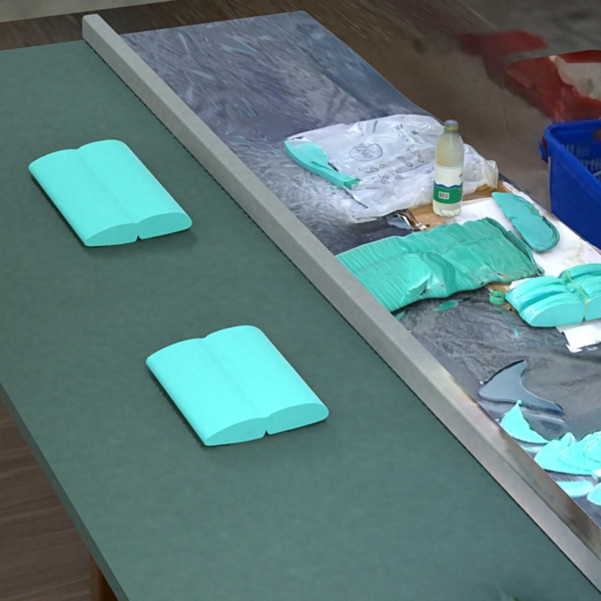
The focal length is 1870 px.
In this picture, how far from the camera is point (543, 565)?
3.10 meters
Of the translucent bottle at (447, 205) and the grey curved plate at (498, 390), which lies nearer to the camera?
The grey curved plate
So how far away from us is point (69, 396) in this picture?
3.51 meters
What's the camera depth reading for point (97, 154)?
4.29 meters
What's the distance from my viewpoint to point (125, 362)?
3.62 meters
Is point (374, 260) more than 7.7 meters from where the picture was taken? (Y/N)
N
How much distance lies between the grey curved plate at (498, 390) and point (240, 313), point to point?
0.57 meters
